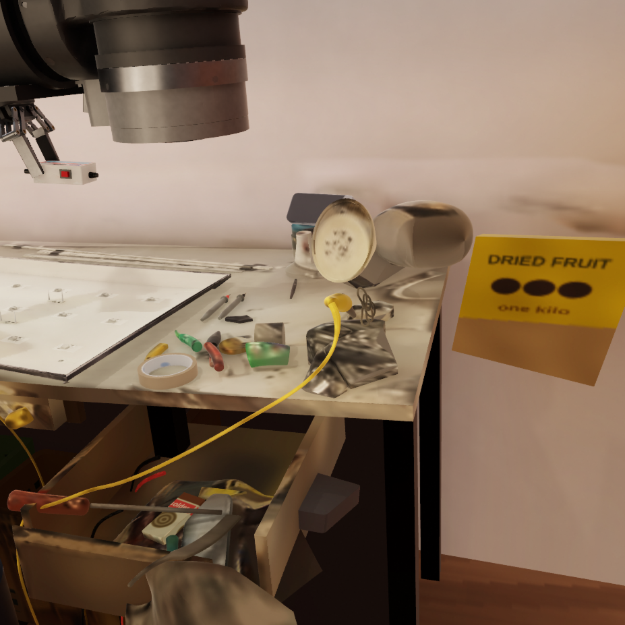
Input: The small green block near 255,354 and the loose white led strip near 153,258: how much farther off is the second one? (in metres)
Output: About 0.62 m
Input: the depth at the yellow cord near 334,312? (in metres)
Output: About 0.81 m
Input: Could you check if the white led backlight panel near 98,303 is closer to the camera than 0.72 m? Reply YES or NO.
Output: NO
